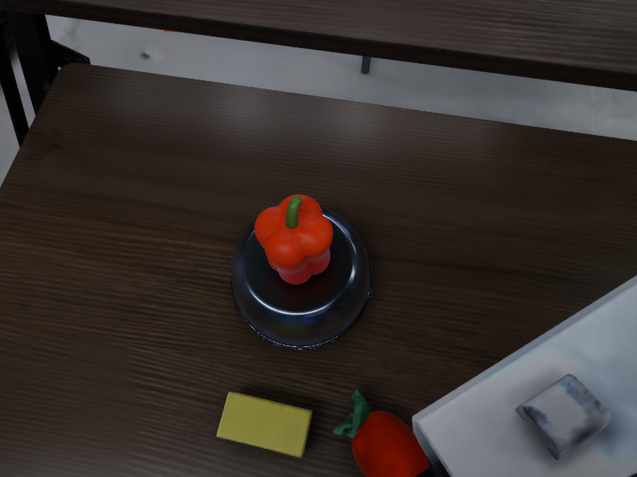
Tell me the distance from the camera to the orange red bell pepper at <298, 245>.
26.0 centimetres
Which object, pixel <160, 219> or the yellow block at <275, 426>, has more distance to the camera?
pixel <160, 219>
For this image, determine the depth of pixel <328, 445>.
31.8 centimetres
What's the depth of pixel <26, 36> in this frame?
42.2 centimetres
